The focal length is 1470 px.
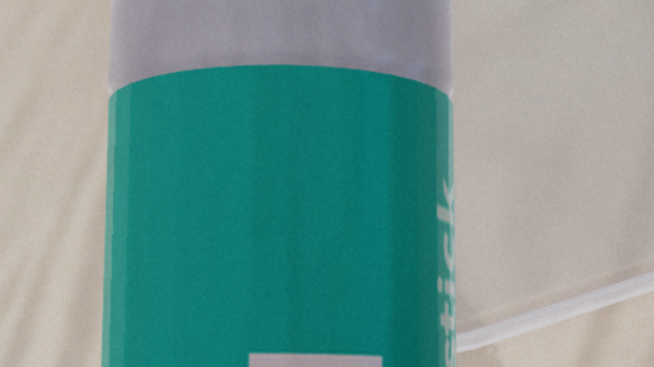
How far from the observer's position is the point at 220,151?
95 mm

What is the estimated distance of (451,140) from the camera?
10.5cm

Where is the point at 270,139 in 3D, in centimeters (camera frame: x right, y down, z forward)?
(-0.4, -0.3, 9.5)

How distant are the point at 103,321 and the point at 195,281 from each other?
11 mm

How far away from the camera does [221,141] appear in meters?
0.095

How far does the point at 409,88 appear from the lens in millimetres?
99

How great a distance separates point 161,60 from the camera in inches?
3.87

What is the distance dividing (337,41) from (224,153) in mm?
10

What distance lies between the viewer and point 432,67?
0.101 m

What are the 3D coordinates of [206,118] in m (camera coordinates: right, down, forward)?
(-0.008, -0.004, 0.096)

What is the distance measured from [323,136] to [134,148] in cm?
1.3

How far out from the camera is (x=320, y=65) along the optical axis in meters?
0.096

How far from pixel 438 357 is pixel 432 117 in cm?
1.6

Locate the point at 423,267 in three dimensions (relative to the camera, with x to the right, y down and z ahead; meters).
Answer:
(0.006, 0.006, 0.098)

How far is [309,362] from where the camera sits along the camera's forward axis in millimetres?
92

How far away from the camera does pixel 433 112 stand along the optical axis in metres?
0.101
